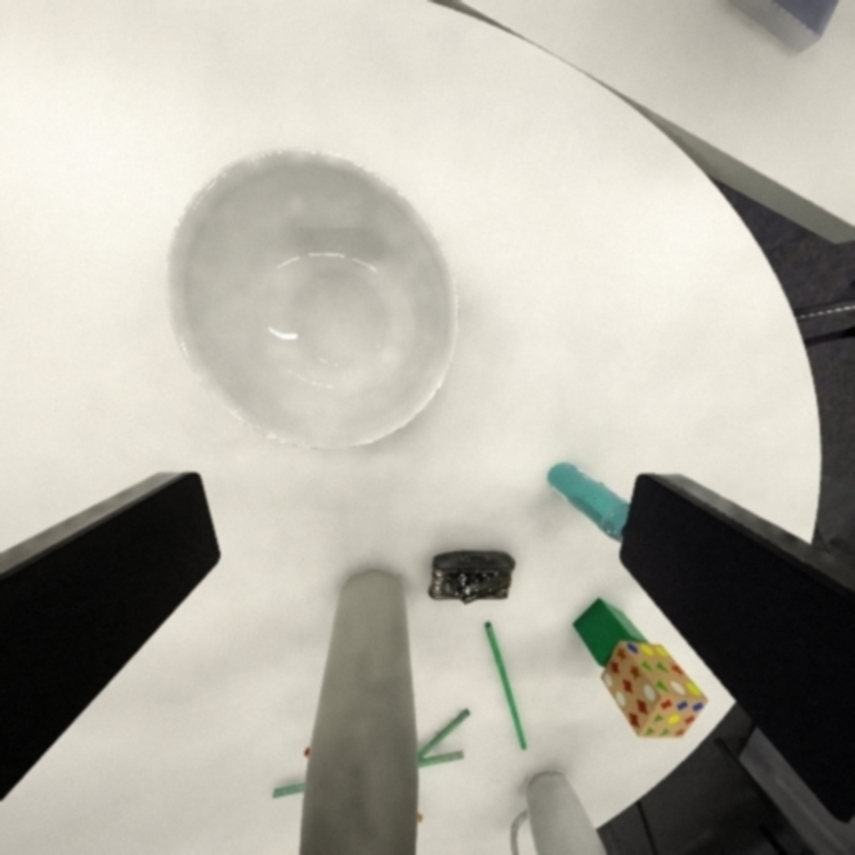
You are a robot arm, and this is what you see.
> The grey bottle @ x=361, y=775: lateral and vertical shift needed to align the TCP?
left 1.3 inches / down 7.6 inches
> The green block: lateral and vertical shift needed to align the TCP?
right 8.1 inches / down 11.3 inches
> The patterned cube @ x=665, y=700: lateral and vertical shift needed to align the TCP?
right 8.6 inches / down 11.1 inches
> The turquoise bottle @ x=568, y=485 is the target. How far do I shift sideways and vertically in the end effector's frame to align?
right 5.2 inches / down 3.8 inches
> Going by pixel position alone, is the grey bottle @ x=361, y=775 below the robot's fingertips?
yes
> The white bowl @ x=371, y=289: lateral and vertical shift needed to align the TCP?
left 1.6 inches / up 2.6 inches
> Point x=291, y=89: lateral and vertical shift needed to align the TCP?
left 3.4 inches / up 7.3 inches
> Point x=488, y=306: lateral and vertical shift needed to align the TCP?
right 2.1 inches / up 2.2 inches
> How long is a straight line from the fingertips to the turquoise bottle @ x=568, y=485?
about 9.5 inches
